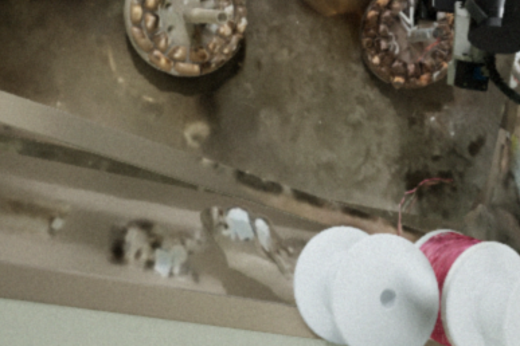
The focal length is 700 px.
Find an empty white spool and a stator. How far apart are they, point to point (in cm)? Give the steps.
Empty white spool: pixel (376, 322), depth ≈ 75.5 cm
Stator: pixel (168, 4), depth ≈ 79.9 cm
Difference in the image plane ≈ 41.8 cm
Depth difference = 79.9 - 75.5 = 4.4 cm
Total distance = √(difference in the image plane² + depth difference²) = √(41.8² + 4.4²) = 42.0 cm
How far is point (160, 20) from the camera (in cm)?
79.1
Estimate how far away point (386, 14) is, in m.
0.939
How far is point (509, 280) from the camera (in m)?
0.795
